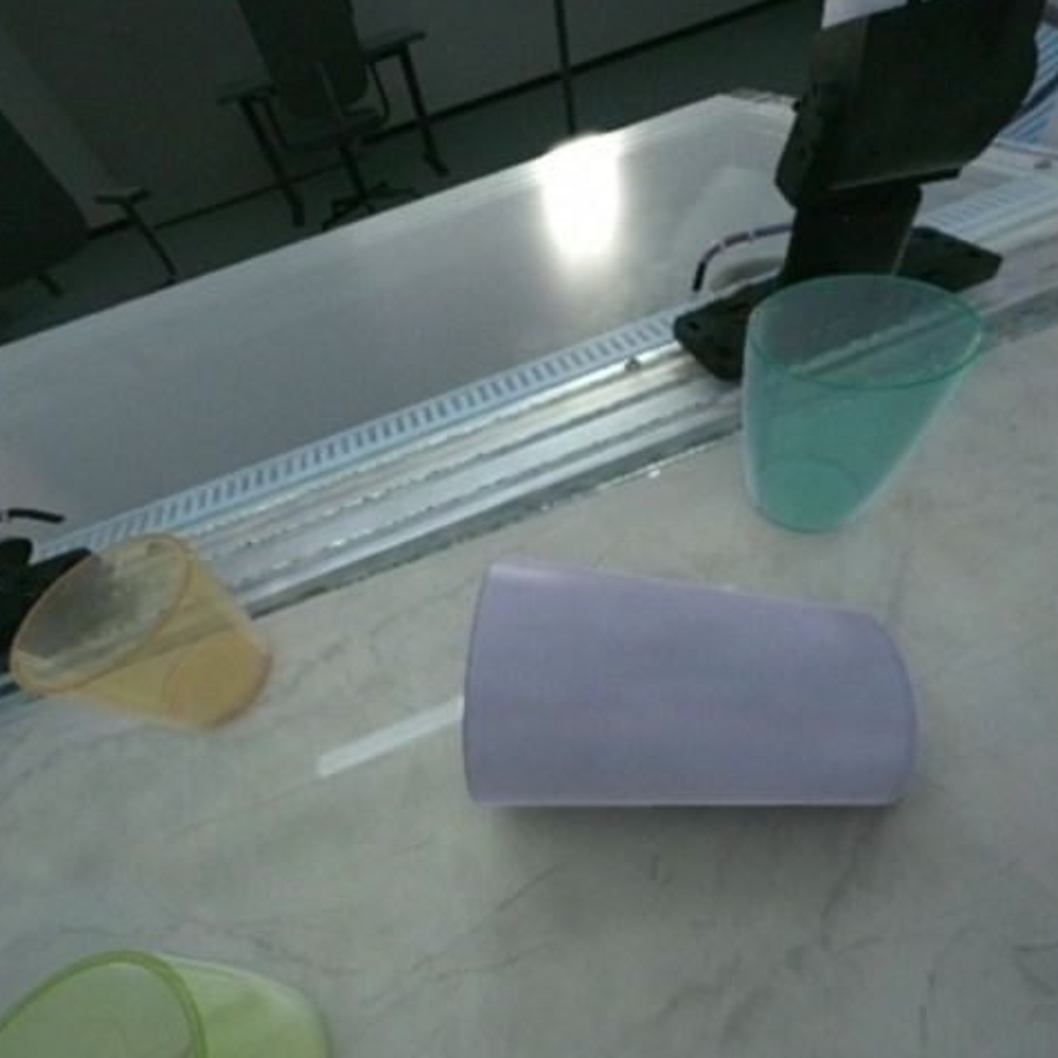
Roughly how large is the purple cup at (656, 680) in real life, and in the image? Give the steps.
True size: about 12.9 cm
Opposite edges: (464, 680), (911, 680)
Size in pixels = 911 - 464 = 447 px
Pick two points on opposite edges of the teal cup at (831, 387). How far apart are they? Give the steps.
True size: about 7.7 cm
Opposite edges: (747, 331), (917, 445)
Size in pixels = sqrt((917 - 747)^2 + (445 - 331)^2) = 205 px
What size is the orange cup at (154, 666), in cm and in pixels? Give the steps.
True size: about 9.5 cm
Opposite edges: (63, 575), (215, 727)
Size in pixels = sqrt((215 - 63)^2 + (727 - 575)^2) = 215 px
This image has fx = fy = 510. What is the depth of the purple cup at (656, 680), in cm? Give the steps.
Distance from the camera = focal length * true size / size in pixels = 510 * 12.9 / 447 = 14.7 cm
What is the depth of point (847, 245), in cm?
28.6
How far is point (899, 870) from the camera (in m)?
0.166
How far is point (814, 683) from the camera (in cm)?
14.6
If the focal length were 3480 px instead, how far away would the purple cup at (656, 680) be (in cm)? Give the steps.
Distance from the camera = focal length * true size / size in pixels = 3480 * 12.9 / 447 = 100.4 cm
